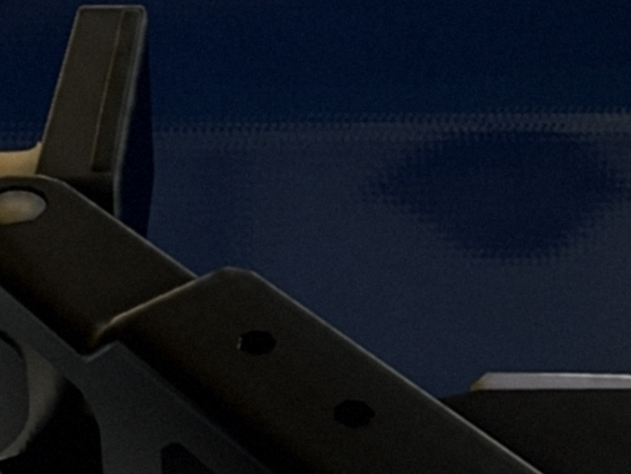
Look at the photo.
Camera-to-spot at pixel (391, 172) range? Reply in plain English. Maybe 332 millimeters.
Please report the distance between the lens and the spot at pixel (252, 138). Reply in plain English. 307 millimeters from the camera.
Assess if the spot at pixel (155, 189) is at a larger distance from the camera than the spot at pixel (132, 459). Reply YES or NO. YES
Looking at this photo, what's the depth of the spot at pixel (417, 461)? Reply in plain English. Estimated at 86 millimeters.
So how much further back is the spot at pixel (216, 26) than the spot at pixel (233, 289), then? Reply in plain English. That's about 201 millimeters.
